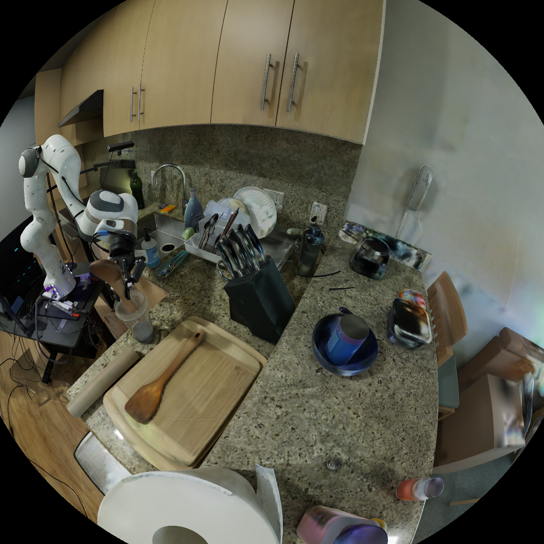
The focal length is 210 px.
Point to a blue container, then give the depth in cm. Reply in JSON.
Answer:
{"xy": [345, 337], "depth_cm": 41.0}

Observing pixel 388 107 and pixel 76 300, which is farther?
pixel 76 300

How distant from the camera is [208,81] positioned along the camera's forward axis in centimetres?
54.6

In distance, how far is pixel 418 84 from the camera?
464 millimetres

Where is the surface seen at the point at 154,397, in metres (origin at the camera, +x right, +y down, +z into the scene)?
(-0.294, 0.314, 0.410)

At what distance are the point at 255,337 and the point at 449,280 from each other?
88.0 cm

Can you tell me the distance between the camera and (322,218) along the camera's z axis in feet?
3.226

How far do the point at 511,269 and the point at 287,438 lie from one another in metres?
1.310

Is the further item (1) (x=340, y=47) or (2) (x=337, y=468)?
(1) (x=340, y=47)

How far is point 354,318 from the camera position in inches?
17.47

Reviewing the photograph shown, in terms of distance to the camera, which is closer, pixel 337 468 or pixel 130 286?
pixel 337 468

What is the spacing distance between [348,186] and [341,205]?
10.1cm

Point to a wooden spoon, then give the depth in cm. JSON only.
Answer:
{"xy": [103, 271], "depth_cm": 35.3}

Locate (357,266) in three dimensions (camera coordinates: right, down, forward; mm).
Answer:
(336, -20, 785)

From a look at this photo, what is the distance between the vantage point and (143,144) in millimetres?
1186

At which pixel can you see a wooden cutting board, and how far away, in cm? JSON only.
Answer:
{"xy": [227, 370], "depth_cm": 52.0}

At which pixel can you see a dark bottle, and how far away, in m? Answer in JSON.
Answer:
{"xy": [312, 246], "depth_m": 0.815}

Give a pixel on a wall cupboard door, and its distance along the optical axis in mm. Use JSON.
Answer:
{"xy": [117, 123], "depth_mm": 819}

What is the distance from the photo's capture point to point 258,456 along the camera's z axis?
296 millimetres

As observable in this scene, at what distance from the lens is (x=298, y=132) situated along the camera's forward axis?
80.4cm

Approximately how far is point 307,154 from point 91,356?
189.0 centimetres

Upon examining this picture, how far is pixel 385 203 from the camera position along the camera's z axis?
0.828 m
